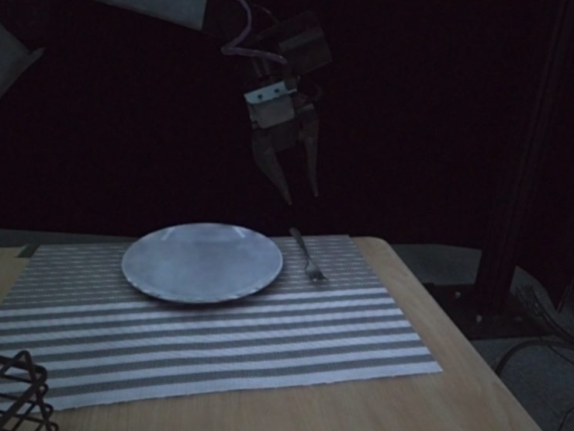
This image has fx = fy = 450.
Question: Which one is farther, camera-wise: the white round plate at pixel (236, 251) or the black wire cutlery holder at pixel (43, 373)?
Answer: the white round plate

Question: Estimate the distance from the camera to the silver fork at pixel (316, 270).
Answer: 0.60 meters

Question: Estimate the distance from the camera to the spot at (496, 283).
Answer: 1.49 meters

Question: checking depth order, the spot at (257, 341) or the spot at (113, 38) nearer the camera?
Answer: the spot at (257, 341)

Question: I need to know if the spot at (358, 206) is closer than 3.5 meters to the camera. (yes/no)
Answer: yes

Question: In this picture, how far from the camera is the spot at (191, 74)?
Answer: 1.32 meters

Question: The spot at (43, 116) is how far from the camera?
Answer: 1.39 meters

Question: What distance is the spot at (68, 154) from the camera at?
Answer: 1.44 meters

